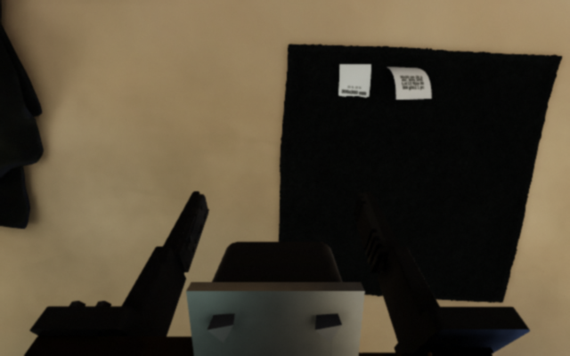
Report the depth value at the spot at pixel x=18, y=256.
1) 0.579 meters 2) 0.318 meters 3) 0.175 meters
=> 2
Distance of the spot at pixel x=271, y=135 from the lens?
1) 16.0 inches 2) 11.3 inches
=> 2
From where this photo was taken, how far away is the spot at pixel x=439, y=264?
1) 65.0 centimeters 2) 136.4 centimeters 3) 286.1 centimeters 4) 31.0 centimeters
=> 4
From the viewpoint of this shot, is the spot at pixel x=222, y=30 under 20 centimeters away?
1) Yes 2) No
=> 2
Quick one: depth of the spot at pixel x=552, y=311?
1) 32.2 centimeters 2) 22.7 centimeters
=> 1
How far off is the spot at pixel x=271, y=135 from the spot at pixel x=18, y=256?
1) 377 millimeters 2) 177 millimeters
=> 1
